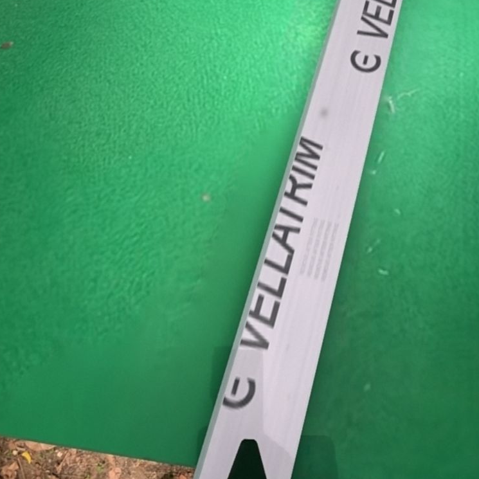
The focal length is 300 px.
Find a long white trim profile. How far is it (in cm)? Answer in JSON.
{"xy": [285, 278], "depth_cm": 14.3}
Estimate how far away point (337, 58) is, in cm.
17.3
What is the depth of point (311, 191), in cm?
15.3
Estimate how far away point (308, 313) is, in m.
0.139
